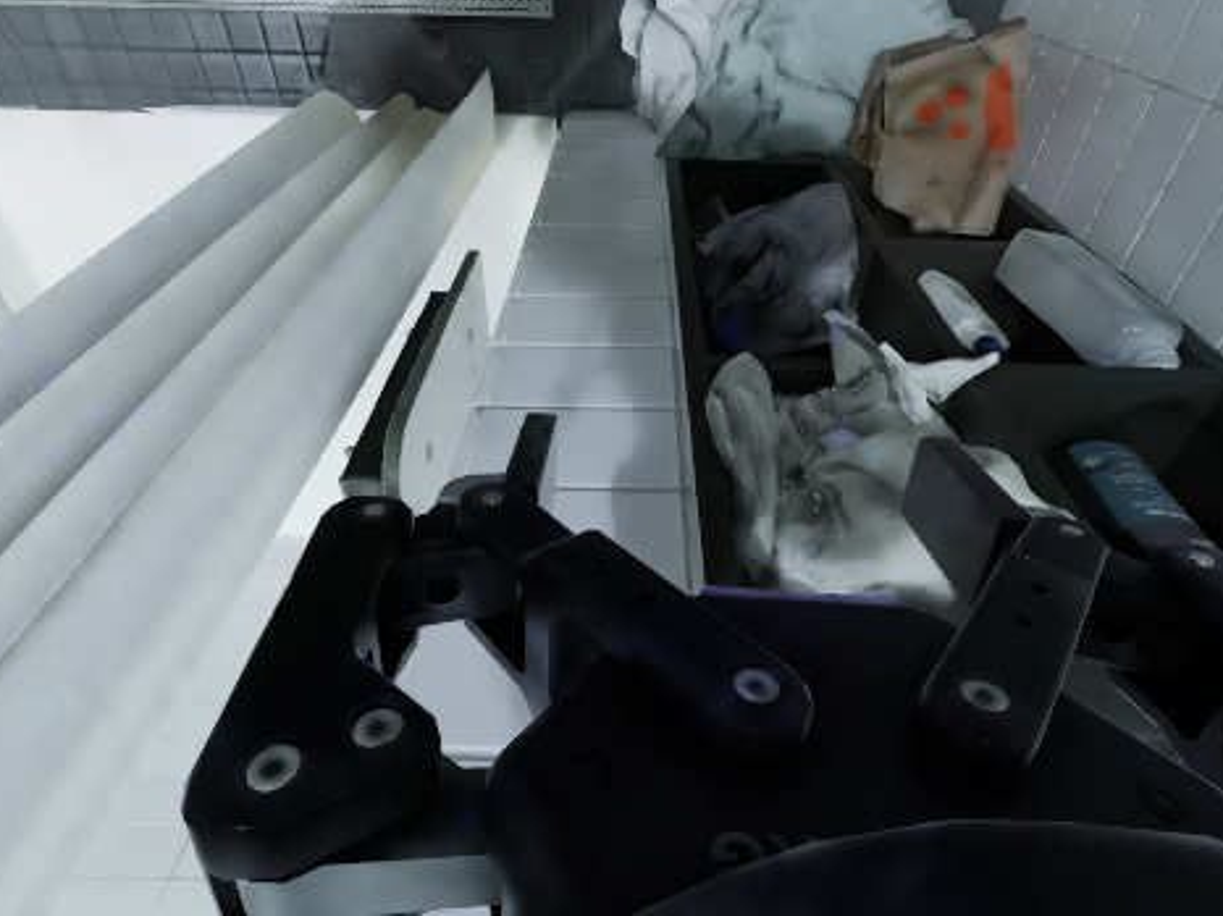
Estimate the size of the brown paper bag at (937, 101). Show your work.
Actual size ≈ 23.2 cm
Endpoints: (919, 230), (948, 28)
Apparent size = √((948 - 919)² + (230 - 28)²) = 204 px
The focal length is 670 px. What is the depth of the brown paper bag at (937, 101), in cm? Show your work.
Depth = focal length × actual size / apparent size = 670 × 23.2 / 204 = 76.2 cm
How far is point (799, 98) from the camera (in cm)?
85.3
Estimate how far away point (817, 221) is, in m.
0.644
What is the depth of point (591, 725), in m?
0.076
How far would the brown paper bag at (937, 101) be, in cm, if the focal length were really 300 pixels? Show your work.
Depth = focal length × actual size / apparent size = 300 × 23.2 / 204 = 34.1 cm
